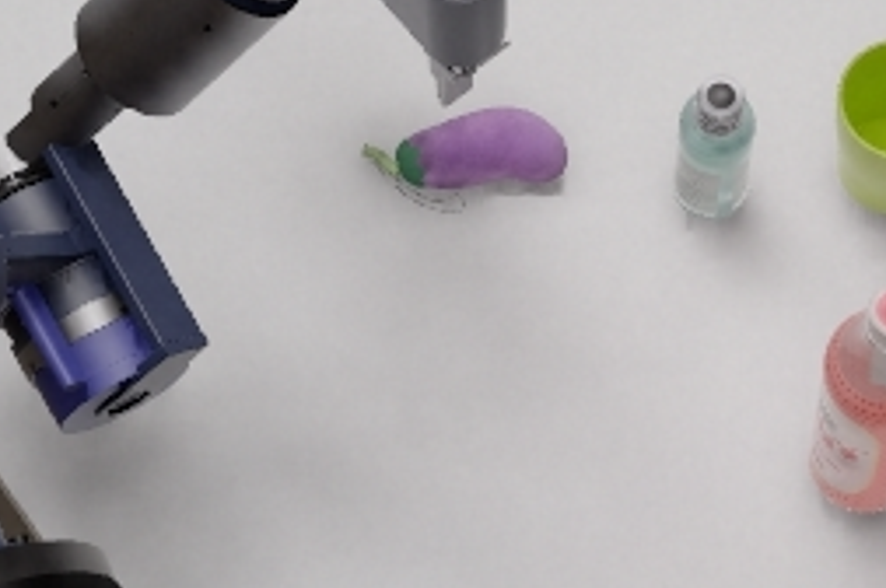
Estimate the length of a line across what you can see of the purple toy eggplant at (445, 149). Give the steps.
True span ≈ 11.2 cm
Opposite edges: (360, 157), (563, 140)
Apparent span = √((563 - 360)² + (157 - 140)²) = 204 px
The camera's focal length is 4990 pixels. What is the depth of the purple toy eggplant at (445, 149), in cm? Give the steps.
Depth = focal length × true span / apparent span = 4990 × 11.2 / 204 = 274.0 cm
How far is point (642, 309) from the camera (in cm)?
272.7
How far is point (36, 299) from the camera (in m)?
2.495
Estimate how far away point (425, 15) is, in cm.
249.7
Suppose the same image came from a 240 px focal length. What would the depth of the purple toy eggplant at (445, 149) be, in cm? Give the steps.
Depth = focal length × true span / apparent span = 240 × 11.2 / 204 = 13.2 cm
